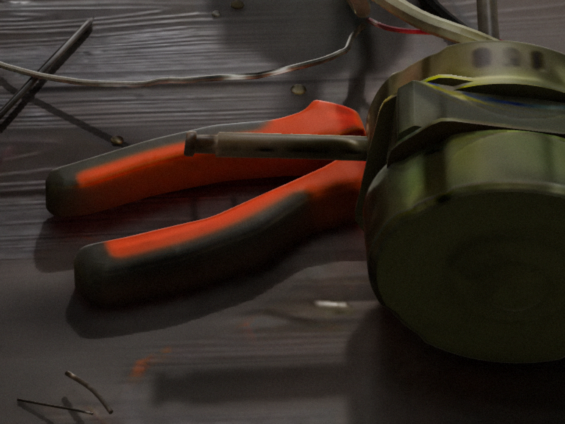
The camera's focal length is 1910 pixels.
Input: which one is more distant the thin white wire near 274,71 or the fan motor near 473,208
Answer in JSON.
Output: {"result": "thin white wire"}
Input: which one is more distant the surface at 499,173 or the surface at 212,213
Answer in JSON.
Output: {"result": "surface at 212,213"}
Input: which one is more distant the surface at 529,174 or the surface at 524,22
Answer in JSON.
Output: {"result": "surface at 524,22"}
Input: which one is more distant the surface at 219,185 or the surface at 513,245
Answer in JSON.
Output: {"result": "surface at 219,185"}
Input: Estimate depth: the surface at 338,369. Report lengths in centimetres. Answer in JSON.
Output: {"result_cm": 72.0}
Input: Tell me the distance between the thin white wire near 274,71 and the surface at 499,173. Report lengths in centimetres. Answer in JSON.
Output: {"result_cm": 17.4}
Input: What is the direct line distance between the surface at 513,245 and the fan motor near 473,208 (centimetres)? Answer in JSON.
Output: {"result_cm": 2.2}
